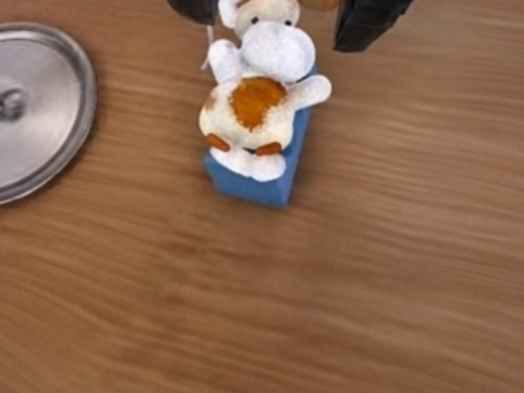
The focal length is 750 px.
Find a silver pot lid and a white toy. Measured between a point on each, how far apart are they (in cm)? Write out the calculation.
Silver pot lid: at (16, 131), depth ≈ 33.7 cm
White toy: at (266, 26), depth ≈ 27.4 cm
Offset in the image plane ≈ 11.5 cm
Depth offset = 33.7 - 27.4 = 6.3 cm
Distance = √(offset in the image plane² + depth offset²) = √(11.5² + 6.3²) = 13.1 cm
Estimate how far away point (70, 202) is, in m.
0.322
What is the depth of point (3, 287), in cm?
31.1
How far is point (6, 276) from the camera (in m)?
0.312
